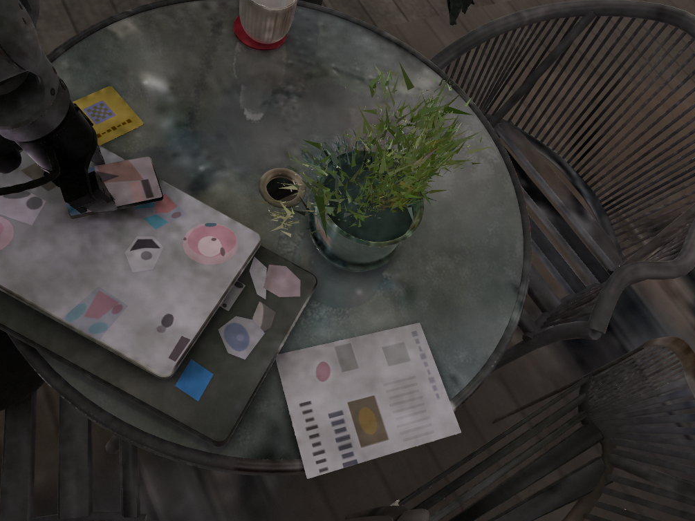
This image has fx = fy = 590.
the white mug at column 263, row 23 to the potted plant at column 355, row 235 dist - 39.9 centimetres
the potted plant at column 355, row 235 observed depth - 75.0 centimetres
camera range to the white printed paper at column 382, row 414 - 73.4 centimetres
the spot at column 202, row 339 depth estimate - 70.0 centimetres
